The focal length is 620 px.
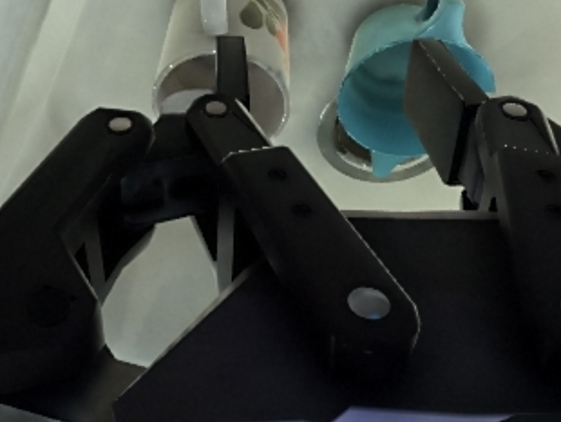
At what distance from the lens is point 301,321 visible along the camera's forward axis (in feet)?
0.275

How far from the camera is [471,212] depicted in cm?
10.6

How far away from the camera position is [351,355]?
0.243ft

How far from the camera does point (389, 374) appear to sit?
2.99 inches

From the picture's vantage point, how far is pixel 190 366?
0.079 meters

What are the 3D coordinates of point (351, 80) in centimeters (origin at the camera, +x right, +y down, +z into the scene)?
(4.9, -9.3, 43.4)

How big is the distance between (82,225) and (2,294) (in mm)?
20

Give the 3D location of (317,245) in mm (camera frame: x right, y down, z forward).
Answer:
(4, 4, 84)

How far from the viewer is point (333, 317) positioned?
2.95 inches

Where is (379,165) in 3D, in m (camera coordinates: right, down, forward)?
(0.067, -0.034, 0.442)

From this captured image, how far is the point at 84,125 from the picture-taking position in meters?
0.111

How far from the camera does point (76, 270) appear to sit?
8.3cm

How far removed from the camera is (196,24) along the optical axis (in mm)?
354
